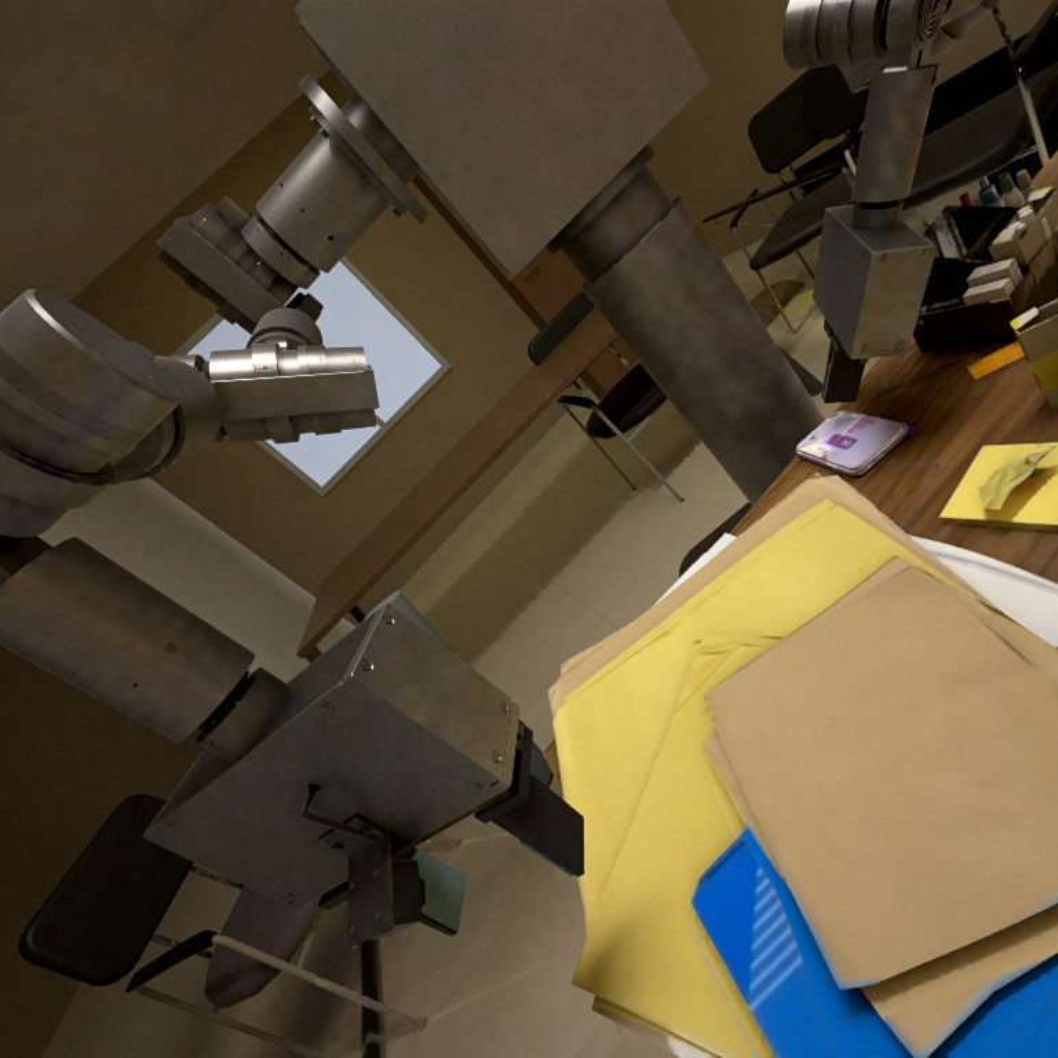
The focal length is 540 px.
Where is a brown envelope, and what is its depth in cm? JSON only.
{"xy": [874, 813], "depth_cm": 25.8}
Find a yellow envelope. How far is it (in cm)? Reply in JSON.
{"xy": [682, 1049], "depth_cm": 26.3}
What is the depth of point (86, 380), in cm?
17.3
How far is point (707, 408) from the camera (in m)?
0.722
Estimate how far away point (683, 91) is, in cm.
55.5
